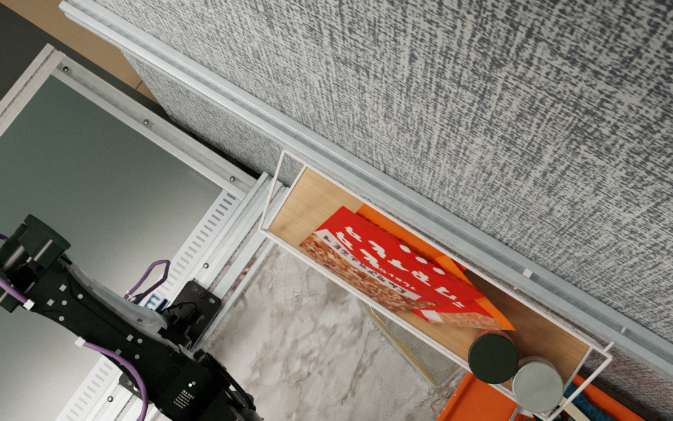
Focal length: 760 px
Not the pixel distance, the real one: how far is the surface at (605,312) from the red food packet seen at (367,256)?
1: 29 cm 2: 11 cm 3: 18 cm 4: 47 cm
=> 1: 29 cm
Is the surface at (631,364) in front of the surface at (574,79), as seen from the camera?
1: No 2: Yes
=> 1: No
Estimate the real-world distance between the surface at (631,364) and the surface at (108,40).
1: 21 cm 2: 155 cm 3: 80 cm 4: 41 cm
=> 3: 80 cm
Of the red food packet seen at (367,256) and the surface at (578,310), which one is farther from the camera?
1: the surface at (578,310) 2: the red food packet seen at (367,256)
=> 2: the red food packet seen at (367,256)
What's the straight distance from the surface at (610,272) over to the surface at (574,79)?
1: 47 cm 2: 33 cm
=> 2: 33 cm
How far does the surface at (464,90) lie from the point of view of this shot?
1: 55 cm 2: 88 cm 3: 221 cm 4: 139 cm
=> 1: 55 cm
